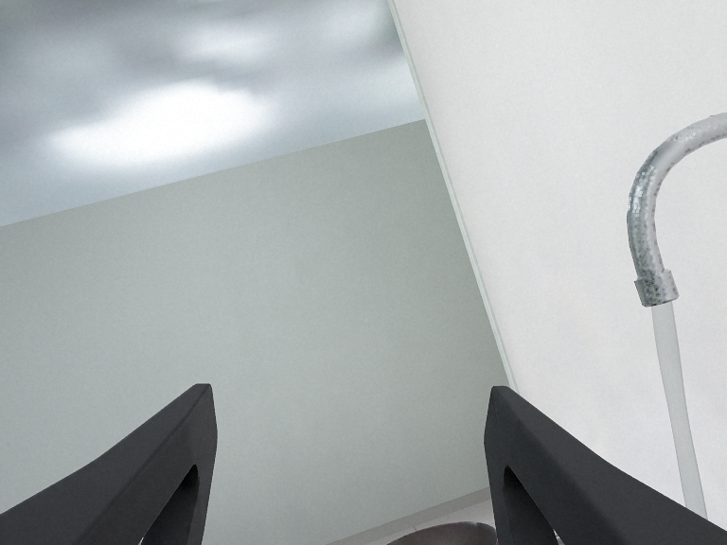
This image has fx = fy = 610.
Operator: How far from the grey metallic tap near column 641, row 215 is the point at column 30, row 540?
Robot: A straight line from the point at column 30, row 540 to the grey metallic tap near column 641, row 215 would be 401mm long.
Operator: what depth is the grey metallic tap near column 641, row 215 at
Robot: The camera sees the grey metallic tap near column 641, row 215 at a depth of 396mm.
Operator: Find the distance between the point at column 201, row 474 and the camera.
Robot: As far as I can tell, the point at column 201, row 474 is 105mm from the camera.
